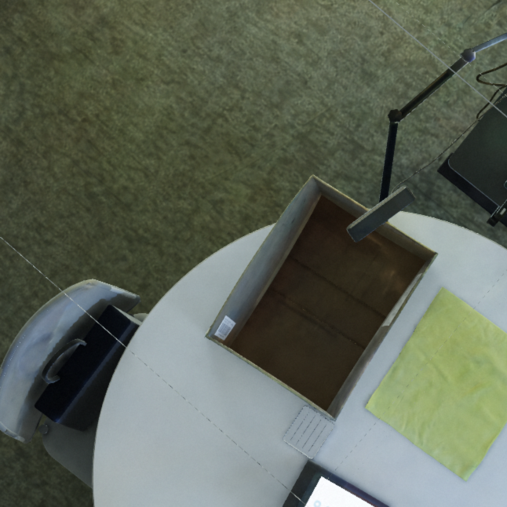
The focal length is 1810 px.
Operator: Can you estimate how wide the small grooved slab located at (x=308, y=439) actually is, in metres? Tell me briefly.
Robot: About 0.09 m, judging by the image.
